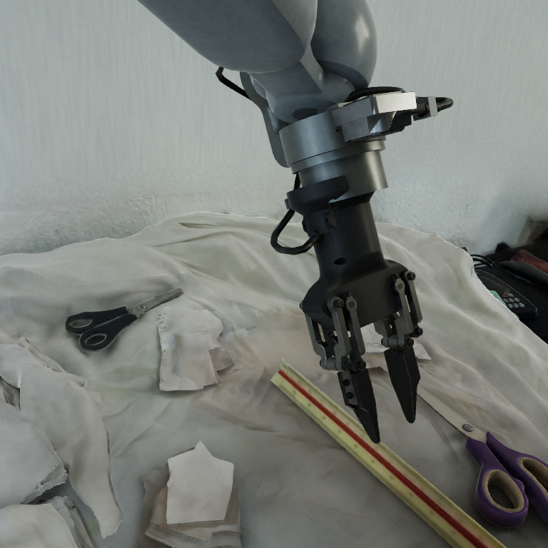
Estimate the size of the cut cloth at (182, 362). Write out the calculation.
True size ≈ 4.8 cm
Opposite edges: (161, 362), (211, 362)
Size in pixels = 211 - 161 = 50 px
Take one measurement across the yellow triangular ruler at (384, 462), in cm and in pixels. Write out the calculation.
True size ≈ 2.6 cm
Opposite edges: (374, 475), (394, 452)
Size in pixels = √((394 - 374)² + (475 - 452)²) = 30 px
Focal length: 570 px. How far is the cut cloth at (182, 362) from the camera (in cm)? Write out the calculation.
Depth = focal length · true size / size in pixels = 570 · 4.8 / 50 = 54.7 cm
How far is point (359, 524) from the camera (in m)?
0.421
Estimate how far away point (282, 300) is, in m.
0.663
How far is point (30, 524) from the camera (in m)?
0.371
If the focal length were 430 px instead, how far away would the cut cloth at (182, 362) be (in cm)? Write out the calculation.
Depth = focal length · true size / size in pixels = 430 · 4.8 / 50 = 41.3 cm
